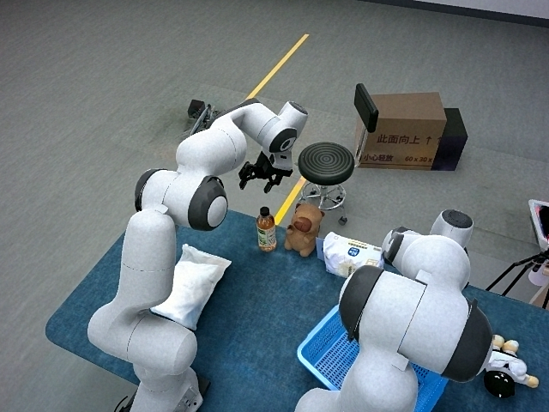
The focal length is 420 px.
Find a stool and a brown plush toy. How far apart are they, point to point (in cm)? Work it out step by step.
Stool: at (327, 163), depth ≈ 225.0 cm
Brown plush toy: at (302, 222), depth ≈ 139.7 cm
Gap in the image plane ≈ 34.2 cm
Depth gap = 225.0 - 139.7 = 85.3 cm
Distance = sqrt(gap in the image plane^2 + depth gap^2) = sqrt(34.2^2 + 85.3^2) = 91.9 cm
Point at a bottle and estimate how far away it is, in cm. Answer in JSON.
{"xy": [269, 239], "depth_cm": 145.9}
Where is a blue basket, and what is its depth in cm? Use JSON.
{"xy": [327, 320], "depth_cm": 121.9}
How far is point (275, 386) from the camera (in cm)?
120.3
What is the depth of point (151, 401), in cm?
107.0
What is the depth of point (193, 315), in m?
1.32
